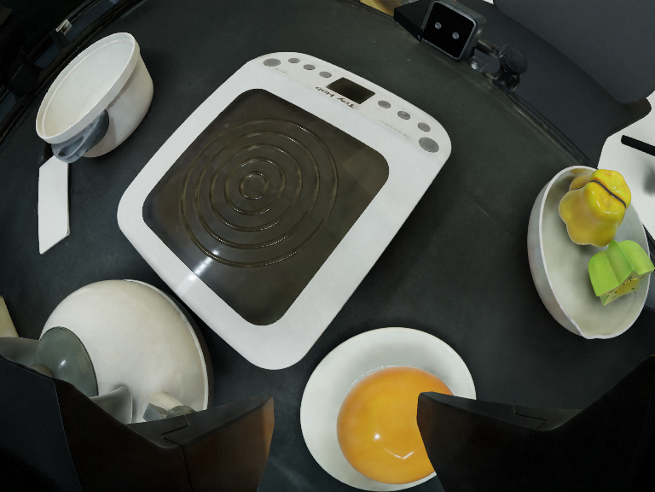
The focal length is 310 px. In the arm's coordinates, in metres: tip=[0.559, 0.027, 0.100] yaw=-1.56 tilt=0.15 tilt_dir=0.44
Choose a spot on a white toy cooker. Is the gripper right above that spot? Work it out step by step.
White toy cooker: at (243, 254)
Going straight down, the gripper lands at: (346, 372)
Gap right in the image ≈ -0.052 m
Gap up in the image ≈ 0.063 m
Image right, in the arm's axes = (cos(yaw), sin(yaw)) = (cos(-1.56), sin(-1.56)) = (0.011, -1.000)
Image up, in the arm's axes = (-sin(yaw), cos(yaw)) = (1.000, 0.011)
Move = gap right * image right + gap up * image up = -0.052 * (0.011, -1.000) + 0.063 * (1.000, 0.011) = (0.062, 0.053) m
Goal = tip + move = (0.559, 0.027) + (0.062, 0.053) = (0.621, 0.080) m
Length of the move = sqrt(0.062^2 + 0.053^2) = 0.082 m
Lined up (within 0.02 m)? 0.082 >= 0.02, so no
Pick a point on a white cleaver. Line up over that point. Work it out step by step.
White cleaver: at (54, 178)
Going straight down, the gripper lands at: (346, 372)
Gap right in the image ≈ -0.283 m
Gap up in the image ≈ 0.148 m
Image right, in the arm's axes = (cos(yaw), sin(yaw)) = (cos(-1.56), sin(-1.56)) = (0.011, -1.000)
Image up, in the arm's axes = (-sin(yaw), cos(yaw)) = (1.000, 0.011)
Move = gap right * image right + gap up * image up = -0.283 * (0.011, -1.000) + 0.148 * (1.000, 0.011) = (0.145, 0.285) m
Goal = tip + move = (0.559, 0.027) + (0.145, 0.285) = (0.704, 0.312) m
Length of the move = sqrt(0.145^2 + 0.285^2) = 0.320 m
Lined up before moving (within 0.02 m)? 0.320 >= 0.02, so no
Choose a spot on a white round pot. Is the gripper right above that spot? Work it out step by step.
White round pot: at (71, 114)
Going straight down, the gripper lands at: (346, 372)
Gap right in the image ≈ -0.272 m
Gap up in the image ≈ 0.213 m
Image right, in the arm's axes = (cos(yaw), sin(yaw)) = (cos(-1.56), sin(-1.56)) = (0.011, -1.000)
Image up, in the arm's axes = (-sin(yaw), cos(yaw)) = (1.000, 0.011)
Move = gap right * image right + gap up * image up = -0.272 * (0.011, -1.000) + 0.213 * (1.000, 0.011) = (0.210, 0.274) m
Goal = tip + move = (0.559, 0.027) + (0.210, 0.274) = (0.769, 0.301) m
Length of the move = sqrt(0.210^2 + 0.274^2) = 0.345 m
Lined up (within 0.02 m)? 0.345 >= 0.02, so no
